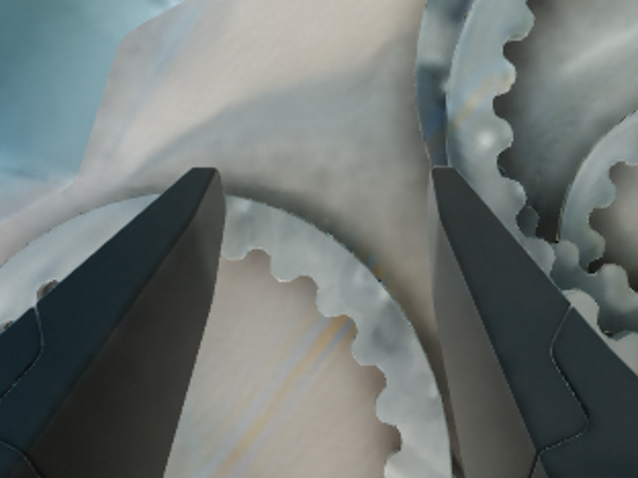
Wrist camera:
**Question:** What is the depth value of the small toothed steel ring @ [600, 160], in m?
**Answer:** It's about 0.129 m away.

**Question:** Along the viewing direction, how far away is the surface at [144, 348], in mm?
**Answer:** Depth: 78 mm.

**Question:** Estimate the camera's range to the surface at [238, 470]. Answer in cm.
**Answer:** It's roughly 14.2 cm from the lens.

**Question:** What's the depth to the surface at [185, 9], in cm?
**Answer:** The camera is 14.3 cm from the surface at [185, 9].

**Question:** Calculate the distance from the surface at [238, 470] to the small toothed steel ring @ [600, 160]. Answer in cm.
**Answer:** Looks like 10.4 cm.

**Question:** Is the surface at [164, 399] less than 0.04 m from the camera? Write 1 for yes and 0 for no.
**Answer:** 0

